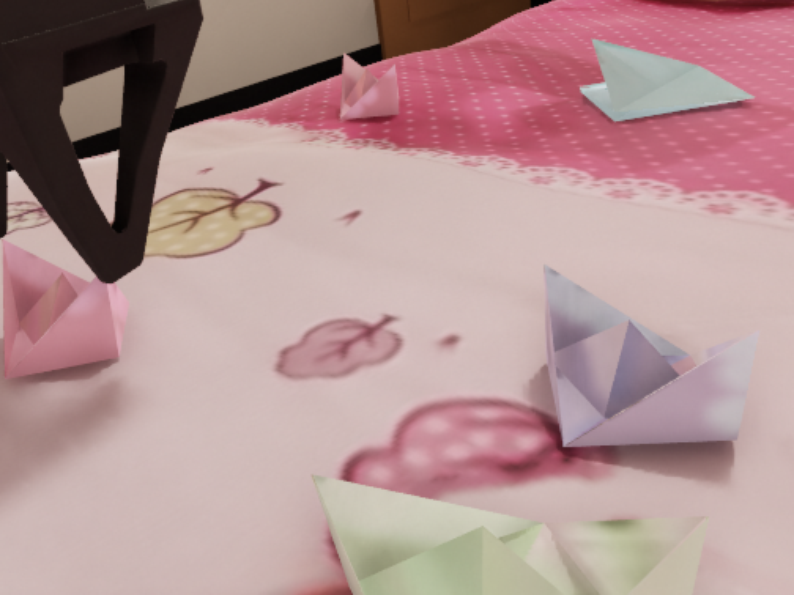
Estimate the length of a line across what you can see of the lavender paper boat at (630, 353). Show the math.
Actual size ≈ 4.6 cm
Opposite edges: (546, 356), (754, 351)
Size in the image = √((754 - 546)² + (356 - 351)²) = 208 px
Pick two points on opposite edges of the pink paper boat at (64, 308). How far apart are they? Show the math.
Actual size ≈ 4.0 cm
Opposite edges: (3, 309), (129, 307)
Size in the image = √((129 - 3)² + (309 - 307)²) = 126 px
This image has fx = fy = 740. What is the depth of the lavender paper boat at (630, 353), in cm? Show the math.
Depth = focal length · actual size / size in the image = 740 · 4.6 / 208 = 16.4 cm
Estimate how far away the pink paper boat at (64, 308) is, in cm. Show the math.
Depth = focal length · actual size / size in the image = 740 · 4.0 / 126 = 23.5 cm
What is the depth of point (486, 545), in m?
0.12
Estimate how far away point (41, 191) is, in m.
0.18
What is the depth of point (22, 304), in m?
0.26
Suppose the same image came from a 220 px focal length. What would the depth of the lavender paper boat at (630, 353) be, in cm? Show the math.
Depth = focal length · actual size / size in the image = 220 · 4.6 / 208 = 4.9 cm
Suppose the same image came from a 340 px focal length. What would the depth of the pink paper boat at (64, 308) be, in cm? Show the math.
Depth = focal length · actual size / size in the image = 340 · 4.0 / 126 = 10.8 cm
